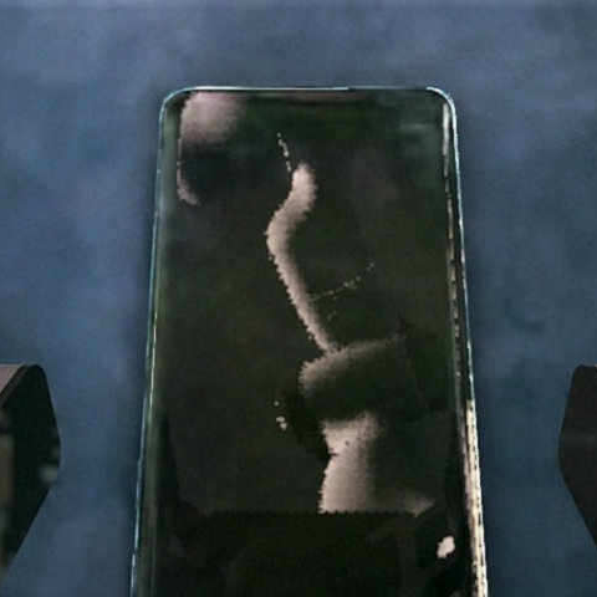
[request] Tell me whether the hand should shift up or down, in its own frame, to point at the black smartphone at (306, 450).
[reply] down
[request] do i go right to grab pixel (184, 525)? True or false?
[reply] False.
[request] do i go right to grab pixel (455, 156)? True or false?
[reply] True.
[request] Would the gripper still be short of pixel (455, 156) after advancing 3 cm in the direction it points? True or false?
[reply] True.
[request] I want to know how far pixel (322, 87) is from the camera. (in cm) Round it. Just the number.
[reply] 17
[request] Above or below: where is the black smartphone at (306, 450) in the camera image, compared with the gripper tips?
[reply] Below.
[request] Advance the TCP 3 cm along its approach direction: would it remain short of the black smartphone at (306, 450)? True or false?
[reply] False.
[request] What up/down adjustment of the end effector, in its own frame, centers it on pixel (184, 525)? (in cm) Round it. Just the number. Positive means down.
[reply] 4
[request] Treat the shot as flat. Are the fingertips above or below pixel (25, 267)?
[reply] Below.
